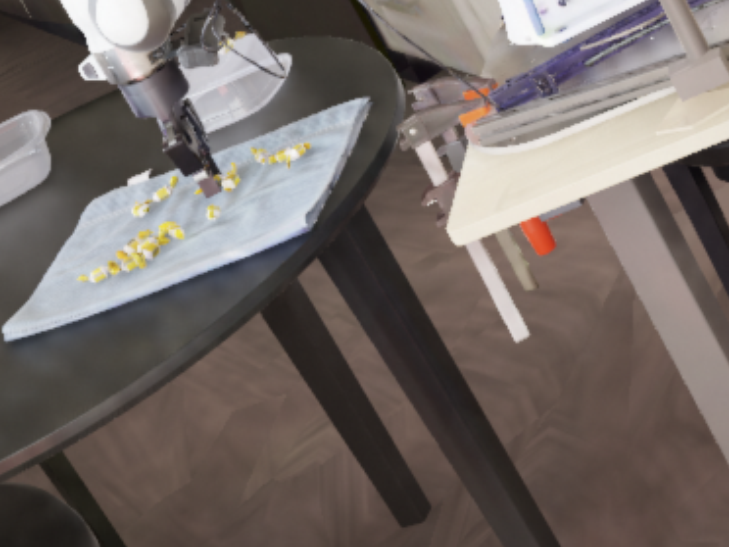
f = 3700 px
What's the range from the camera to the empty clear plastic container located at (8,149), in meters?
The camera is 4.99 m from the empty clear plastic container located at (8,149).
What's the range from the camera to the point at (512,28), in meters?
The camera is 4.20 m from the point at (512,28).
What's the range from the camera to the point at (106,295), in meters?
The camera is 4.37 m from the point at (106,295).
What's the range from the camera to the point at (51,397), in meters?
The camera is 4.20 m from the point at (51,397).
What's the range from the camera to the point at (326,461), in meters?
The camera is 5.55 m from the point at (326,461).
What's the range from the camera to the point at (124,397), in meters?
The camera is 4.12 m from the point at (124,397).
The empty clear plastic container located at (8,149) from the point at (106,295), distance, in meters?
I'd say 0.67 m.
Give me the range from the camera to the point at (322,453). Answer in meters.
Maybe 5.58 m.
